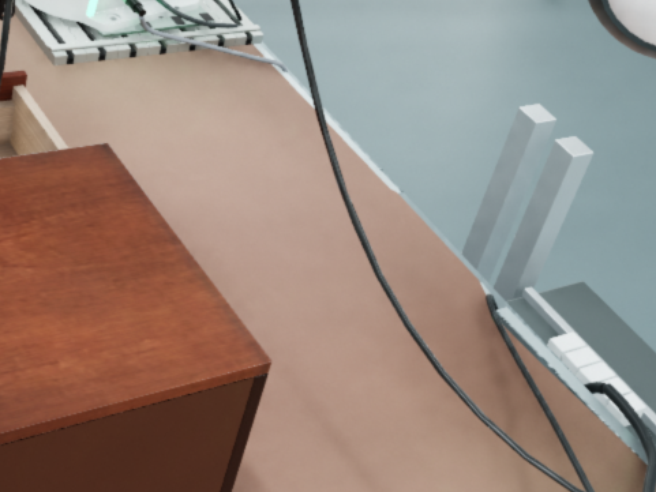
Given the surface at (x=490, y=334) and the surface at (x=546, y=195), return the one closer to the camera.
The surface at (x=490, y=334).
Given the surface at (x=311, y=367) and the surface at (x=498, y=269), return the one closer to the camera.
The surface at (x=311, y=367).
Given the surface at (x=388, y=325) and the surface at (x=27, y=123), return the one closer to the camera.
The surface at (x=27, y=123).
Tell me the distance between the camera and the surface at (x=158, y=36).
160 cm.
